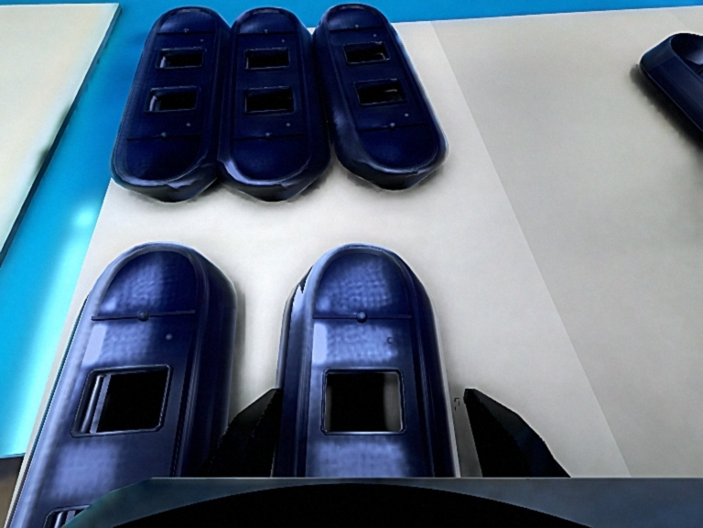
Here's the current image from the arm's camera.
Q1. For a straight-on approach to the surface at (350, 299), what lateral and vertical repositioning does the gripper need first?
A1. 0.8 cm to the left; 2.4 cm up

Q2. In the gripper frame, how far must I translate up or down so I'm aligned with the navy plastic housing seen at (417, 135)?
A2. 7.7 cm up

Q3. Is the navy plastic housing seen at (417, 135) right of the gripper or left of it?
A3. right

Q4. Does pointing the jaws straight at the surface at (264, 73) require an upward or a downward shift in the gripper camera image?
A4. up

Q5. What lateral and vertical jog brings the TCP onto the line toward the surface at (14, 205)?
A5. 18.1 cm to the left; 4.4 cm up

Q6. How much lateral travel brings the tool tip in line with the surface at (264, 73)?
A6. 5.8 cm to the left

